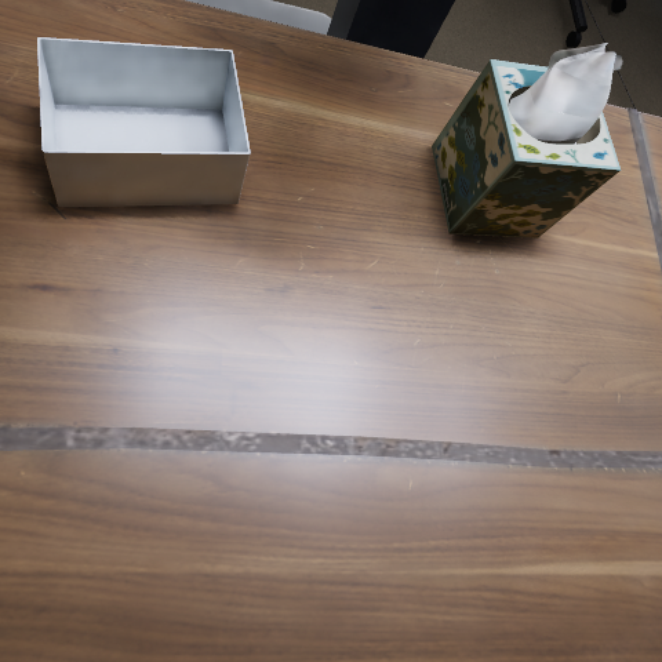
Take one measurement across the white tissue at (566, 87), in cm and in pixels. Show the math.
Physical size ≈ 6.4 cm
Endpoints: (547, 70), (598, 117)
Size in pixels = sqrt((598 - 547)^2 + (117 - 70)^2) = 69 px
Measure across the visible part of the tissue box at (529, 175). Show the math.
Physical size ≈ 15.4 cm
Endpoints: (452, 114), (572, 209)
Size in pixels = sqrt((572 - 452)^2 + (209 - 114)^2) = 153 px
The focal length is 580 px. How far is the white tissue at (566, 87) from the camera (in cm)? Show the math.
Distance from the camera = focal length * physical size / size in pixels = 580 * 6.4 / 69 = 53.8 cm
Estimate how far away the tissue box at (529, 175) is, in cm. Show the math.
Distance from the camera = focal length * physical size / size in pixels = 580 * 15.4 / 153 = 58.4 cm
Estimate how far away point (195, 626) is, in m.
0.420
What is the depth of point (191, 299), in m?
0.505
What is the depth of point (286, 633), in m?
0.435
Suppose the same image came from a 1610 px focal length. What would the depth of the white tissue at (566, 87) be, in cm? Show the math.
Distance from the camera = focal length * physical size / size in pixels = 1610 * 6.4 / 69 = 149.3 cm
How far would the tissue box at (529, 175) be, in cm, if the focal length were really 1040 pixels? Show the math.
Distance from the camera = focal length * physical size / size in pixels = 1040 * 15.4 / 153 = 104.7 cm
